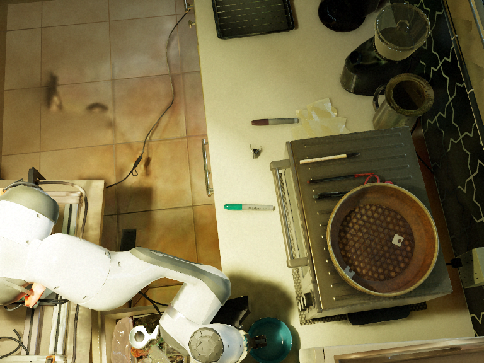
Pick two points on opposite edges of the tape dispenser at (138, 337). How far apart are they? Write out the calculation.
True size ≈ 8.2 cm
Opposite edges: (128, 337), (157, 337)
Apparent size = 157 − 128 = 29 px
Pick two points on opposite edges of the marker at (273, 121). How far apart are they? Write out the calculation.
True size ≈ 13.8 cm
Opposite edges: (251, 123), (297, 119)
Apparent size = √((297 − 251)² + (123 − 119)²) = 46 px
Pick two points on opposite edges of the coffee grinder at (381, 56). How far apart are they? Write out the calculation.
True size ≈ 30.7 cm
Opposite edges: (355, 94), (417, 7)
Apparent size = √((417 − 355)² + (94 − 7)²) = 107 px
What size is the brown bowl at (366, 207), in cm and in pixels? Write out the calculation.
True size ≈ 25.2 cm
Opposite edges: (382, 182), (382, 296)
Apparent size = 296 − 182 = 114 px
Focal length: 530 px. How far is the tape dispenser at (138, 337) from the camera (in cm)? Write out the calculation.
Distance = focal length × true size / apparent size = 530 × 8.2 / 29 = 149.9 cm
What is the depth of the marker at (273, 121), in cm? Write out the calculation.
Distance = focal length × true size / apparent size = 530 × 13.8 / 46 = 159.0 cm
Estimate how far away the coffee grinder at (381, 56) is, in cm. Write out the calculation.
Distance = focal length × true size / apparent size = 530 × 30.7 / 107 = 152.1 cm
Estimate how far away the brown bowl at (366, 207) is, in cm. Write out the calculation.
Distance = focal length × true size / apparent size = 530 × 25.2 / 114 = 117.2 cm
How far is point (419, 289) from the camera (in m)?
1.181
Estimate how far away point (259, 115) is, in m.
1.602
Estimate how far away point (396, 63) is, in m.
1.462
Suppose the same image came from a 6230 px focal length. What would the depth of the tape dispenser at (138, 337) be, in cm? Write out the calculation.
Distance = focal length × true size / apparent size = 6230 × 8.2 / 29 = 1761.6 cm
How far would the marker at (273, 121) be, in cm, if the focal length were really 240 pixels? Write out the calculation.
Distance = focal length × true size / apparent size = 240 × 13.8 / 46 = 72.0 cm
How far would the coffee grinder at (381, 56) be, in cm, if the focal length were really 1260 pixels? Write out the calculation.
Distance = focal length × true size / apparent size = 1260 × 30.7 / 107 = 361.5 cm
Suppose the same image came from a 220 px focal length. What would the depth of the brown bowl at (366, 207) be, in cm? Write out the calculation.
Distance = focal length × true size / apparent size = 220 × 25.2 / 114 = 48.6 cm
